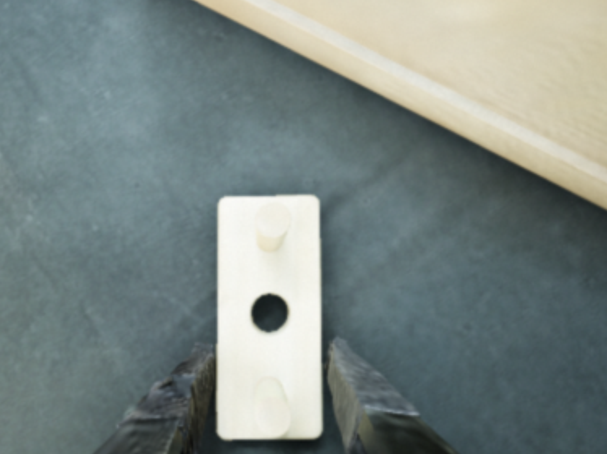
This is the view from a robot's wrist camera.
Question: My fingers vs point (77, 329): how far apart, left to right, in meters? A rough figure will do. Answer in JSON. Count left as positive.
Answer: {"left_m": 0.06}

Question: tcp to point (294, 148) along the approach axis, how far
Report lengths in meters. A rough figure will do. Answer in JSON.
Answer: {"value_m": 0.05}

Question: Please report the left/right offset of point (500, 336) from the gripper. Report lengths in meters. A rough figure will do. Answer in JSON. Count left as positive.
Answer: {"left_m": -0.07}

